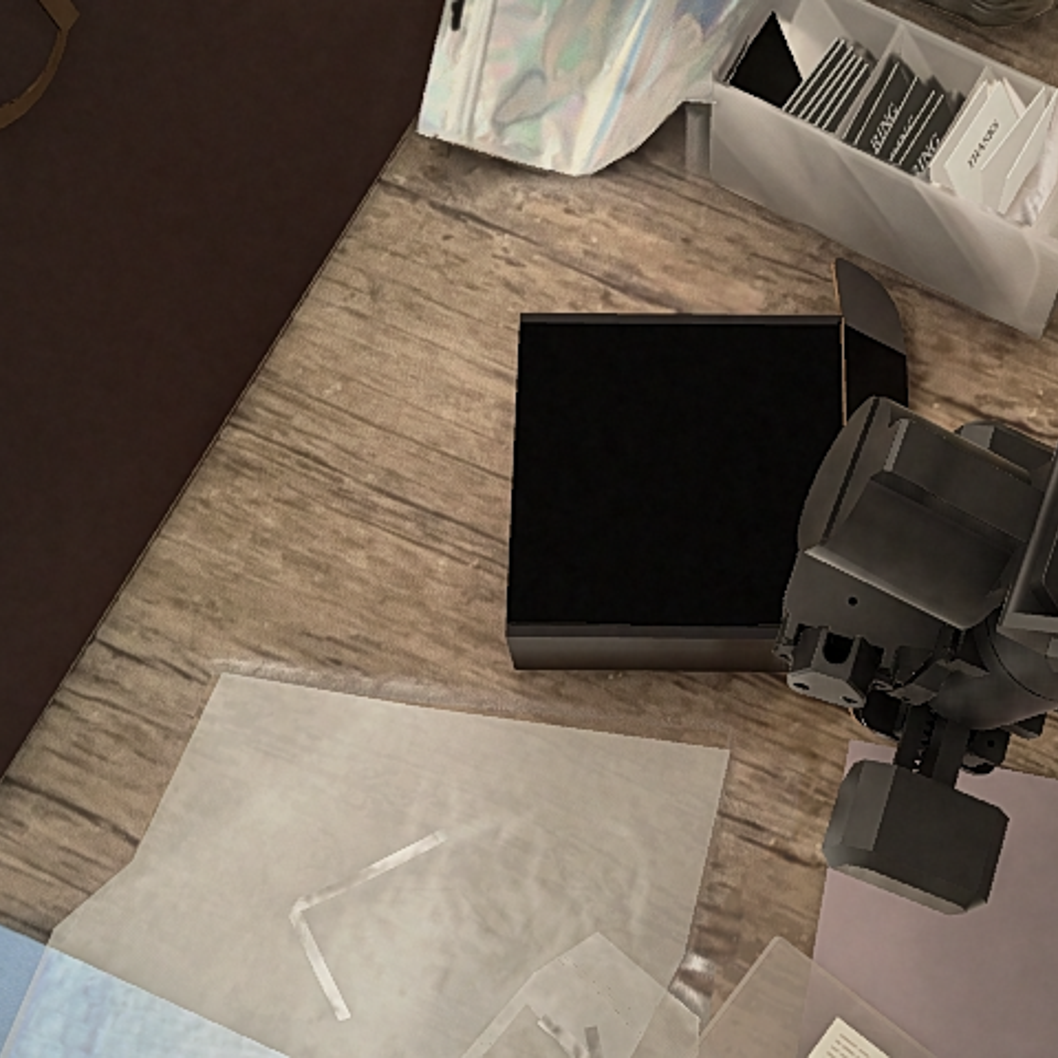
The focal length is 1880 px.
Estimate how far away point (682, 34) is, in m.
0.996
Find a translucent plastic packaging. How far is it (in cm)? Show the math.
Location: (173, 926)
Edge pixels: (126, 867), (685, 952)
Size in the image = sqrt((685 - 126)**2 + (952 - 867)**2) = 565 px
Real size ~ 25.0 cm
Depth = focal length * real size / size in the image = 1880 * 25.0 / 565 = 83.2 cm
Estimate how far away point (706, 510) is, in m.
0.860
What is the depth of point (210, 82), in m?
0.852
